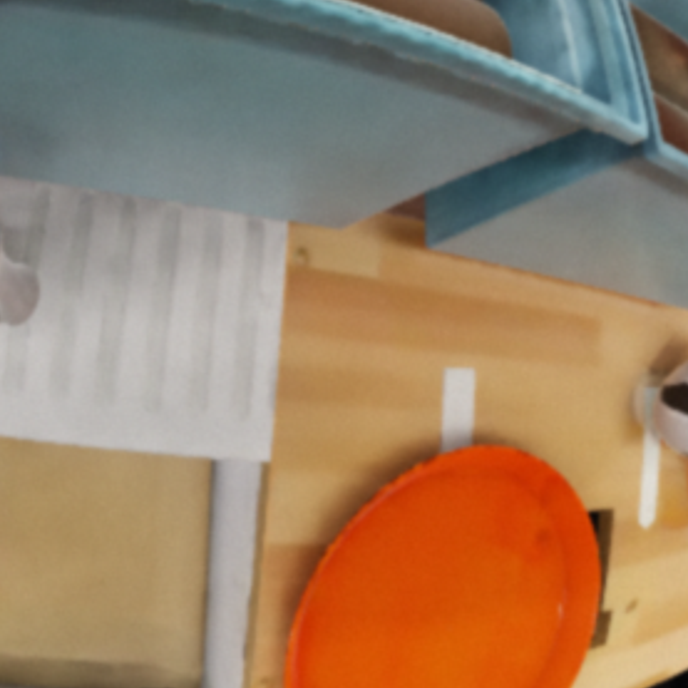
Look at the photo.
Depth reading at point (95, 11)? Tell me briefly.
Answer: 8.0 centimeters, roughly.
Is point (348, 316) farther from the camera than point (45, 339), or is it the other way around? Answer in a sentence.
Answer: Point (348, 316), it's more distant.
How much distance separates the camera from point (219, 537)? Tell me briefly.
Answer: Approximately 29.8 centimeters.
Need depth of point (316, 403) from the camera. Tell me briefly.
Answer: About 25.5 centimeters from the camera.
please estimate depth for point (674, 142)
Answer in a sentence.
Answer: It's about 15.2 centimeters away.
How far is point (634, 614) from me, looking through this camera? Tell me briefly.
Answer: 33.8 centimeters or so.
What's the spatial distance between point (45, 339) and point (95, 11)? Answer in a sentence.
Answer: That's roughly 15.9 centimeters.
